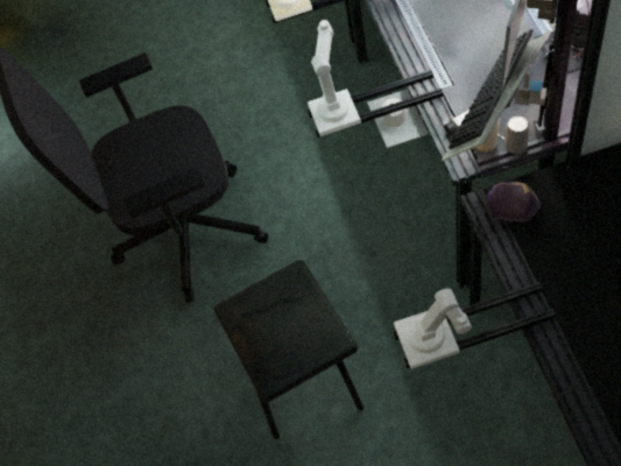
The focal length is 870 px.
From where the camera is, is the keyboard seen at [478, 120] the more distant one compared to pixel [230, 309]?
no

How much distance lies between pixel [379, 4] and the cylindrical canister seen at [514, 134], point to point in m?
0.79 m

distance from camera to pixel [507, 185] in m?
2.46 m

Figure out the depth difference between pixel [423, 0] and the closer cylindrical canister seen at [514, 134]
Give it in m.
0.46 m

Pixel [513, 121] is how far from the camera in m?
2.54 m

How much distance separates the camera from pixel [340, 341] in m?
2.71 m

